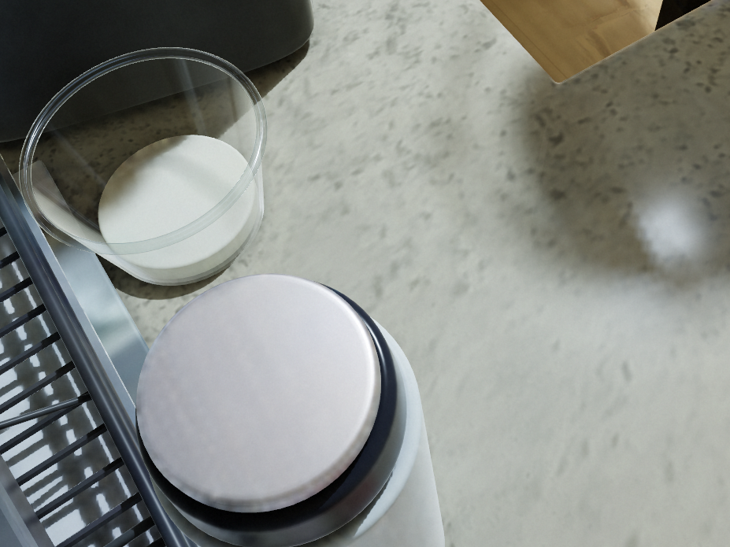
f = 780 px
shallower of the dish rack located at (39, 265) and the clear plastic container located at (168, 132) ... the dish rack
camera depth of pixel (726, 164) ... 0.448 m
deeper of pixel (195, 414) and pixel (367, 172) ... pixel (367, 172)
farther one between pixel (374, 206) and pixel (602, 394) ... pixel (374, 206)
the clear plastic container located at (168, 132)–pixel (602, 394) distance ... 0.298 m
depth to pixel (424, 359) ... 0.414 m
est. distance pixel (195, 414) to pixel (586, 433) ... 0.260 m
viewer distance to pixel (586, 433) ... 0.386 m
